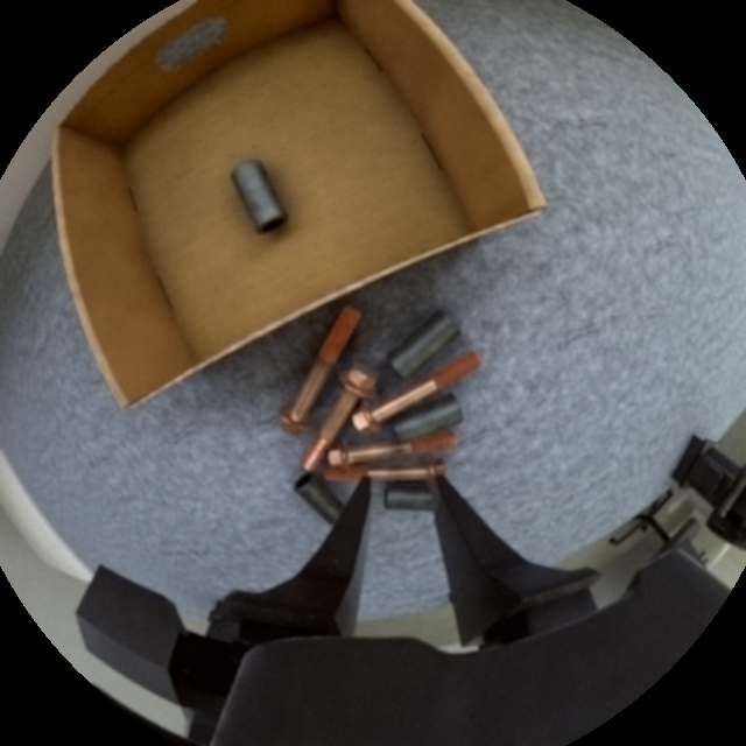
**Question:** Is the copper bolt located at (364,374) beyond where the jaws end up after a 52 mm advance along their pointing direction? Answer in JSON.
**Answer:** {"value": false}

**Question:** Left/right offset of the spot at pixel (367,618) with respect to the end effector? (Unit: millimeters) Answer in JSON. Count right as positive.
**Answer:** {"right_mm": -19}

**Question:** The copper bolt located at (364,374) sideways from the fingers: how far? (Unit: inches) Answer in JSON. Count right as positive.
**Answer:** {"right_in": -0.7}

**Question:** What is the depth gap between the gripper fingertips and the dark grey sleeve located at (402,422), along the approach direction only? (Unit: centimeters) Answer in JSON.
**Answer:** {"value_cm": 3.5}

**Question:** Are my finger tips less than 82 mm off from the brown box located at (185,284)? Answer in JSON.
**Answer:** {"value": false}

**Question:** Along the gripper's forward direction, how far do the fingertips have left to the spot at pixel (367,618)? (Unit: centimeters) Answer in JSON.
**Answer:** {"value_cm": 1.5}

